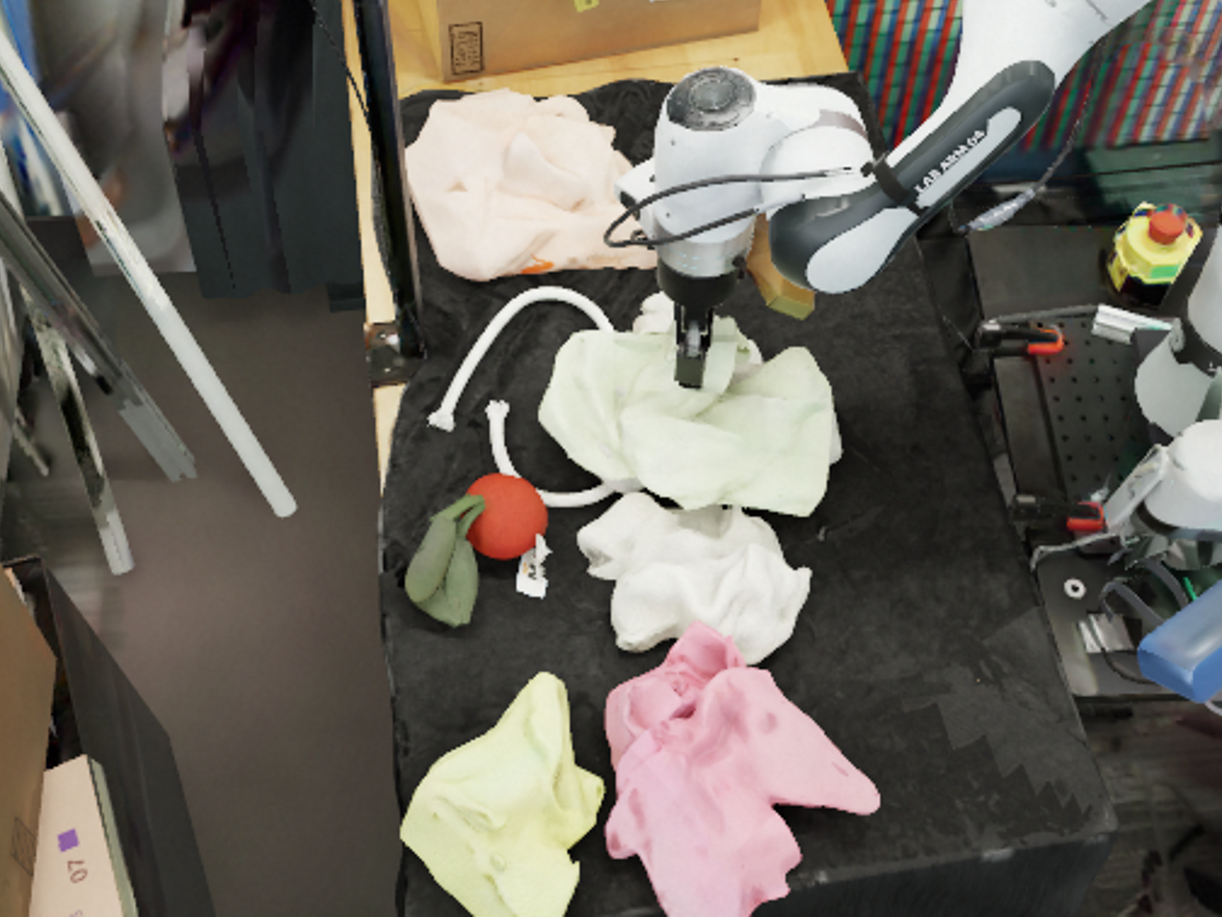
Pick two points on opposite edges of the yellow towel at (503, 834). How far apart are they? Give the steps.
Actual size ~ 14.6 cm
Edge pixels: (443, 887), (579, 769)
Size in the image = sqrt((579 - 443)**2 + (887 - 769)**2) = 180 px
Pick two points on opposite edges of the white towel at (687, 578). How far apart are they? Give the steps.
Actual size ~ 20.5 cm
Edge pixels: (589, 565), (807, 594)
Size in the image = sqrt((807 - 589)**2 + (594 - 565)**2) = 220 px
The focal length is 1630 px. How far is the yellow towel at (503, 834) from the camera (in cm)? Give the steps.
Distance from the camera = focal length * actual size / size in the image = 1630 * 14.6 / 180 = 132.2 cm
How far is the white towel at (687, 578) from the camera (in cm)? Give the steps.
Distance from the camera = focal length * actual size / size in the image = 1630 * 20.5 / 220 = 151.9 cm
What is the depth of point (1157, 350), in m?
1.732
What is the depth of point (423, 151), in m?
1.782
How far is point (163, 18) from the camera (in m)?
2.370
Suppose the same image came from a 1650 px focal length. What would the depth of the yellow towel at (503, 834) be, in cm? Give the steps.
Distance from the camera = focal length * actual size / size in the image = 1650 * 14.6 / 180 = 133.8 cm
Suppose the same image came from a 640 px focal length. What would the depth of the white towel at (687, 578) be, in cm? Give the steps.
Distance from the camera = focal length * actual size / size in the image = 640 * 20.5 / 220 = 59.6 cm
